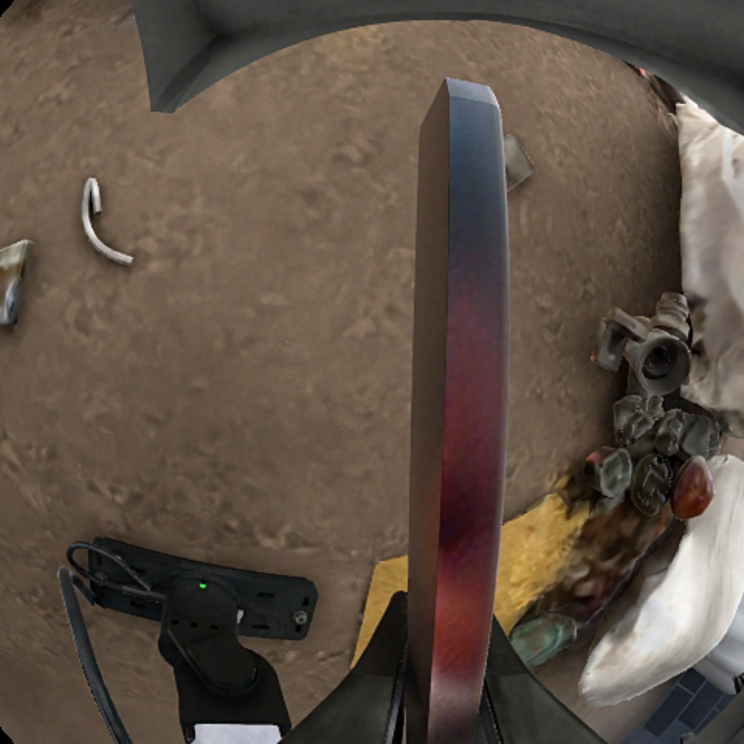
Forward distance along the gripper's pointing direction, fingertips to the grey-green rounded slab located at (537, 640), in m? Digits only.
0.212
I want to point straight at the grey-green rounded slab located at (537, 640). In my camera view, up or down?
down
Left or right: where is the grey-green rounded slab located at (537, 640) relative to the jaws?
right
